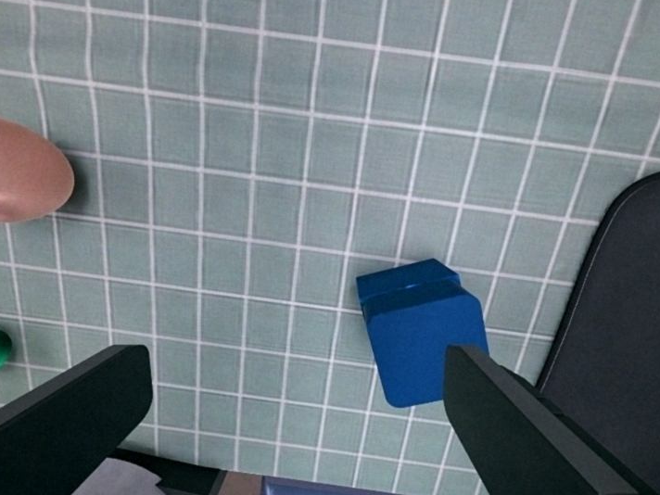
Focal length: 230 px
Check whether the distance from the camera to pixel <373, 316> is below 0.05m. no
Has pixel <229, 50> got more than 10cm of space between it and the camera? yes
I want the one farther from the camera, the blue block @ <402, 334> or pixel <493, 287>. pixel <493, 287>
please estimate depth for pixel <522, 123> ~15.1cm
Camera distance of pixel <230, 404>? ~21.6cm
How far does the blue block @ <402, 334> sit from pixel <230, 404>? ~18.5cm
